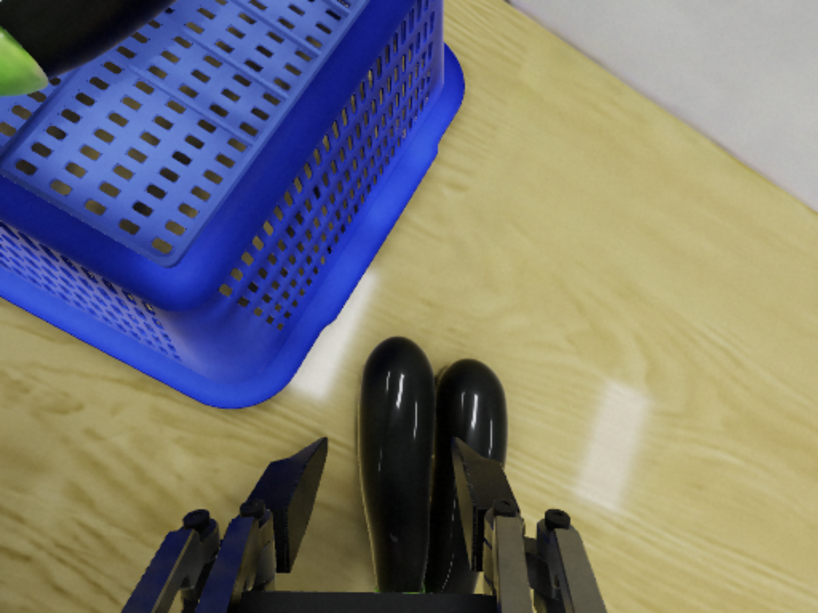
[request] What advance is still needed to bring the fingertips level with the spot at (571, 245)? Tell me briefly.
[reply] About 128 millimetres.
[request] How far ahead, along the approach direction, is the spot at (318, 500) from the gripper fingers? Tell me briefly.
[reply] Roughly 52 millimetres.
[request] From fingertips to the spot at (783, 581), what's the distance? Tell me briefly.
[reply] Estimated at 323 millimetres.
[request] What is the up/down distance the TCP must travel in the tool frame to align with the spot at (571, 245)? Tell me briefly.
[reply] Roughly 82 millimetres up.
[request] what correction lines the end effector up with the spot at (318, 500)? horizontal and vertical
Tell me briefly.
[reply] 43 millimetres to the left and 60 millimetres down.
[request] How should I move, left or right, to get my gripper in line with the spot at (571, 245)? Tell me briefly.
[reply] Right, as far as I can tell.
